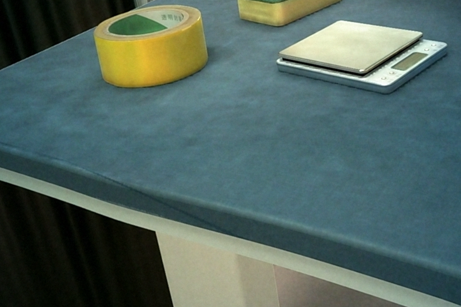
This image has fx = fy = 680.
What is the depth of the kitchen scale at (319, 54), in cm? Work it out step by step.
True span: about 12.9 cm
Opposite edges: (290, 46), (428, 66)
Apparent span = sqrt((428 - 290)^2 + (66 - 46)^2) = 139 px
Distance = focal length * true span / apparent span = 680 * 12.9 / 139 = 63.1 cm
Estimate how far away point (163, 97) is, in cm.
60.6
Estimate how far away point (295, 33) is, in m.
0.719
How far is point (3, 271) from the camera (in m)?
0.875
